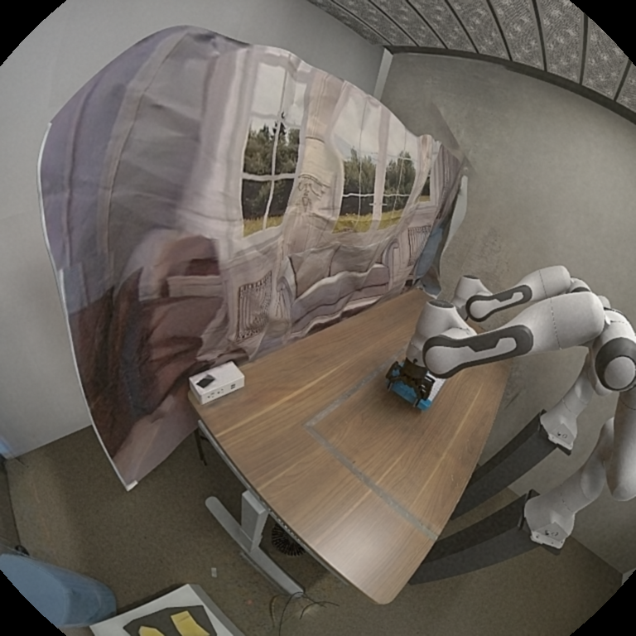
which one closer to camera, point [236, 189] or the white box located at [207, 383]?
=> Point [236, 189] is closer to the camera.
Point [171, 207] or point [603, 298], farther from camera?
=> Point [603, 298] is more distant.
What depth would a depth sensor at the camera report for point [108, 288]?
=> 40.0 centimetres.
point [288, 207] further from lens than point [323, 556]
=> Yes.
The white box located at [207, 383] from point [603, 298], distance?
=> Around 130.7 centimetres.
